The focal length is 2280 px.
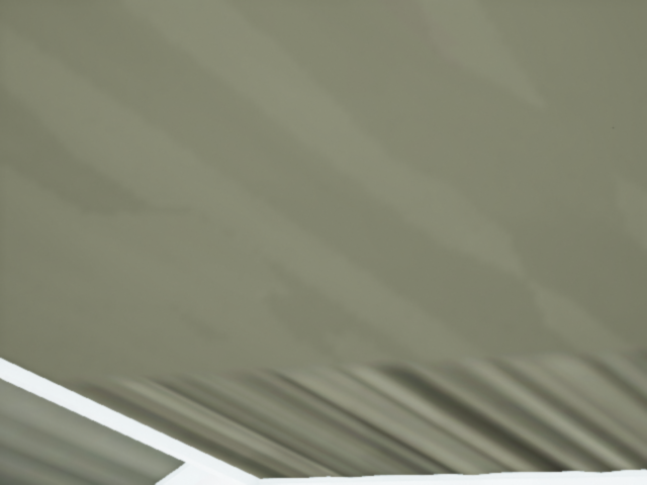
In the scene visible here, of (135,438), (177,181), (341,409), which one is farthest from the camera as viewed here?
(135,438)

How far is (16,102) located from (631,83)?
25.4 centimetres

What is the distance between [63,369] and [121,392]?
0.189 feet

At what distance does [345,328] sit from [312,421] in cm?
22.9

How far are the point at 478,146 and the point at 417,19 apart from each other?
13.4cm

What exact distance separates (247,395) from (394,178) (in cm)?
43.4

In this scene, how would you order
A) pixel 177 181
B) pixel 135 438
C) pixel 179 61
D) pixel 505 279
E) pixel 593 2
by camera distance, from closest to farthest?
pixel 593 2
pixel 179 61
pixel 177 181
pixel 505 279
pixel 135 438

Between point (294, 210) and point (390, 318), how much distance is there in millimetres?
177

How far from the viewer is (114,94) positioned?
923mm

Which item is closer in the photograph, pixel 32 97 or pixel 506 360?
pixel 32 97

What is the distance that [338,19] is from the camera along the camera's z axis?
83.1cm

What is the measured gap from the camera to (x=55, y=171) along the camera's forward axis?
3.349ft

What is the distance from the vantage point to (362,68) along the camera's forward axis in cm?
87.4

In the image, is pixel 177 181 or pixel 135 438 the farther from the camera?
pixel 135 438

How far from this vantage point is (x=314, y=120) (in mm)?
933

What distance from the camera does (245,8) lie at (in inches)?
32.59

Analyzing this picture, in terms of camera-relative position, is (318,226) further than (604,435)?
No

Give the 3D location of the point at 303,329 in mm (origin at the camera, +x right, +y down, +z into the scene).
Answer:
(-11, 48, 1245)

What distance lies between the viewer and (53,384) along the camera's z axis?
1.409 m

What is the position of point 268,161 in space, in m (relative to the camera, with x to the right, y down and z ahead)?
(-0.024, -0.035, 0.985)

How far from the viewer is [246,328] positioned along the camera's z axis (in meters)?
1.253

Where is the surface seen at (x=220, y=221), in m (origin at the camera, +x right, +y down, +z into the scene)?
(-0.048, -0.010, 1.069)

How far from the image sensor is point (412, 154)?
96.2cm
